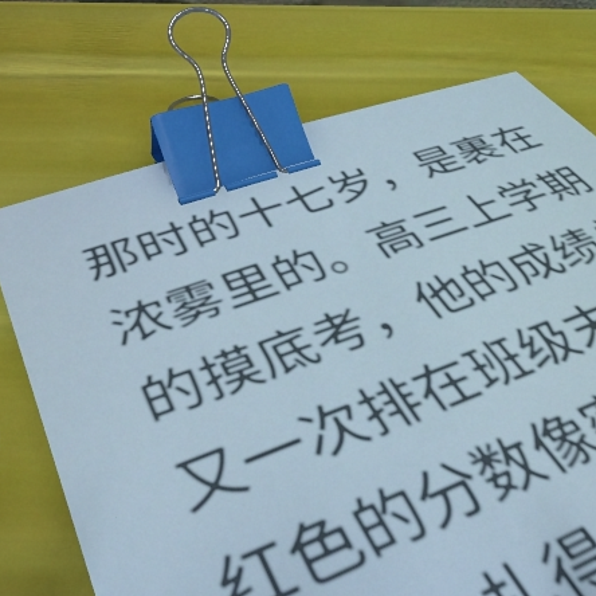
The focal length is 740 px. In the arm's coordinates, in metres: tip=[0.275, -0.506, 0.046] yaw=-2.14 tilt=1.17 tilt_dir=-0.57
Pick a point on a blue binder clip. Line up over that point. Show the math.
Blue binder clip: pixel (197, 153)
Where the gripper would land: (316, 585)
Offset right in the image ≈ -0.034 m
Offset up in the image ≈ 0.139 m
Image right, in the arm's axes = (cos(yaw), sin(yaw)) = (cos(-2.14), sin(-2.14)) = (-0.539, -0.842)
Image up, in the arm's axes = (-sin(yaw), cos(yaw)) = (0.842, -0.539)
Move = offset right · image right + offset up · image up = -0.034 · (-0.539, -0.842) + 0.139 · (0.842, -0.539) = (0.135, -0.046) m
New position = tip + move = (0.275, -0.506) + (0.135, -0.046) = (0.410, -0.552) m
Distance to move = √(0.135² + (-0.046)²) = 0.143 m
Already lined up (within 0.02 m)? 0.143 ≥ 0.02, so no
